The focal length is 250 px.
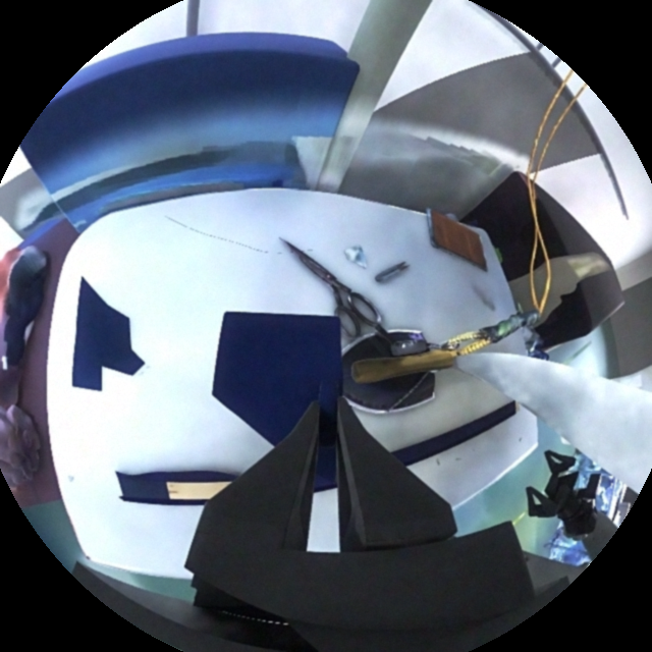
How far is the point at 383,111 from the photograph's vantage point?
2.203ft

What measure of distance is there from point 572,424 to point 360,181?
1238 millimetres

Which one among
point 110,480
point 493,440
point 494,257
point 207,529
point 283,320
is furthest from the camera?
point 494,257

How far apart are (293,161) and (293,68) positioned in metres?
0.252

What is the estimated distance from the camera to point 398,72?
49.5 centimetres

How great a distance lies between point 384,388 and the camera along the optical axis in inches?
16.56

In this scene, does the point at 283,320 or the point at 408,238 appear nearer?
the point at 283,320

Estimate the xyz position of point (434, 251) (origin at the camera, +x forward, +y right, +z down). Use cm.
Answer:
(60.2, 29.5, -20.4)

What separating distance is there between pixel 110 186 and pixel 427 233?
2.938 ft

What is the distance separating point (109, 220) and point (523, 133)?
1656mm

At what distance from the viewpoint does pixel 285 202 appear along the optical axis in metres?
0.521

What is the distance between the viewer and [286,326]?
13.5 cm

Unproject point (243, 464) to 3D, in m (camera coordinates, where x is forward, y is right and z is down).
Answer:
(0.352, -0.138, 0.232)

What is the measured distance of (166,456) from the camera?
0.317 metres

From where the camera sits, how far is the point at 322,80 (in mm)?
306

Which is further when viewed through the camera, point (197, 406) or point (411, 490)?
point (197, 406)

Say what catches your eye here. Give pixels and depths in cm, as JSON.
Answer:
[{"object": "dark scissors", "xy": [321, 270], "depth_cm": 48.0}, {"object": "black iron", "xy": [390, 360], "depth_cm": 33.9}]

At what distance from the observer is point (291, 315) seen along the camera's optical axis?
0.135 m
